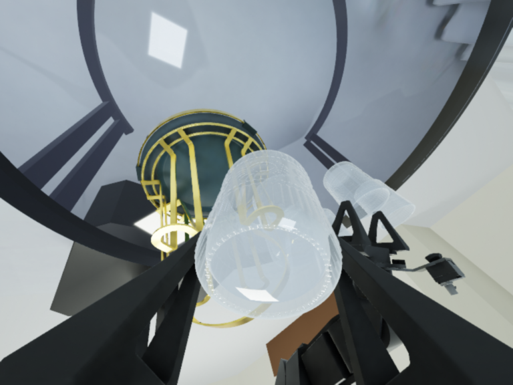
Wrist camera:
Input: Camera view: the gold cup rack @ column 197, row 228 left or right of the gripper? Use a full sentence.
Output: Relative to my fingers, the gold cup rack @ column 197, row 228 is on my left.
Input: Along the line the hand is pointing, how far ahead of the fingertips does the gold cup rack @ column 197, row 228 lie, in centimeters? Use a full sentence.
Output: The gold cup rack @ column 197, row 228 lies ahead of the gripper tips, along the gripper axis, by 3.8 centimeters.
